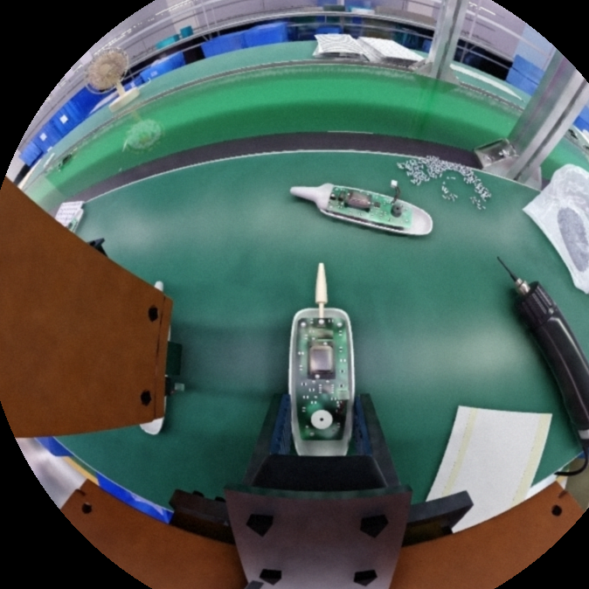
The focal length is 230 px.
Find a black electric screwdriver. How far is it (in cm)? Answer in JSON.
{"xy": [564, 358], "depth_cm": 11.4}
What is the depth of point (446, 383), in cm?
14.3
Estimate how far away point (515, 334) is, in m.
0.151
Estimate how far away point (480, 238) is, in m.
0.179
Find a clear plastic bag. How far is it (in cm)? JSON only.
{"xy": [571, 228], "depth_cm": 14.9}
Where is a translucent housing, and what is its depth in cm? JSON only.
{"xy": [329, 404], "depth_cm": 11.6}
